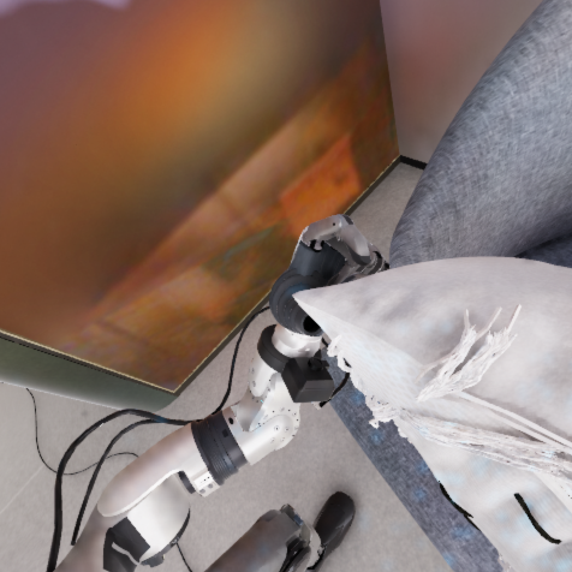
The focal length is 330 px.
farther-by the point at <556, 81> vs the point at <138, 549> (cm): 8
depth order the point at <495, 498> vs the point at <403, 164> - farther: point at <403, 164>
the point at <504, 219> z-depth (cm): 45
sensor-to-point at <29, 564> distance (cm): 104
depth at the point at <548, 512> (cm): 14
